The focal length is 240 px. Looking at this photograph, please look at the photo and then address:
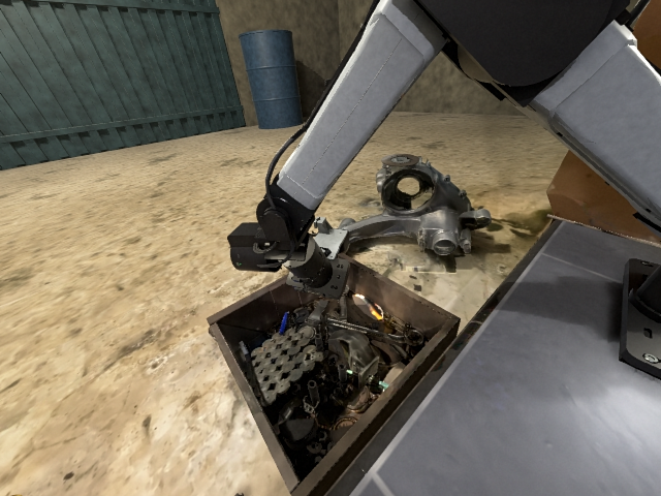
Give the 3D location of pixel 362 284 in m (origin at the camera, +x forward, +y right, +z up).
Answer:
(0.520, 0.068, -0.079)

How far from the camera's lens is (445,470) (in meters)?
0.19

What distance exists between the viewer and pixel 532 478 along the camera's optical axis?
18.1 cm

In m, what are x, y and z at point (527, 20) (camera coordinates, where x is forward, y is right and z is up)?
(0.142, 0.115, 0.134)

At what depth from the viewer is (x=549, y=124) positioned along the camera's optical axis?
186 mm

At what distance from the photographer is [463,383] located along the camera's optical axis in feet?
0.78

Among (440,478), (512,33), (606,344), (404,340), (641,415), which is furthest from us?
(404,340)

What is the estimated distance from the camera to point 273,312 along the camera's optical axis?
48.9 centimetres

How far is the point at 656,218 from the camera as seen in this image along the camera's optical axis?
0.21 m

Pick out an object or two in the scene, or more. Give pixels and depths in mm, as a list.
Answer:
- ring spanner [414,343]: 397 mm
- grey perforated plate [278,382]: 336 mm
- grey mechanical casting [451,211]: 639 mm

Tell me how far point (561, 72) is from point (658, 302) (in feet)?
0.92

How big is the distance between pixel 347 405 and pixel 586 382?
0.27 m

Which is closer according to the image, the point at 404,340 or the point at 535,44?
the point at 535,44

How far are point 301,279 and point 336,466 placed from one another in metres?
0.22

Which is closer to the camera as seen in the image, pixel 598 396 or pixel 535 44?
pixel 535 44

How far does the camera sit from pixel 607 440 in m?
0.20

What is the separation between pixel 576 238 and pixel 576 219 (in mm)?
65

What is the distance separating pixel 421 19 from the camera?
0.530ft
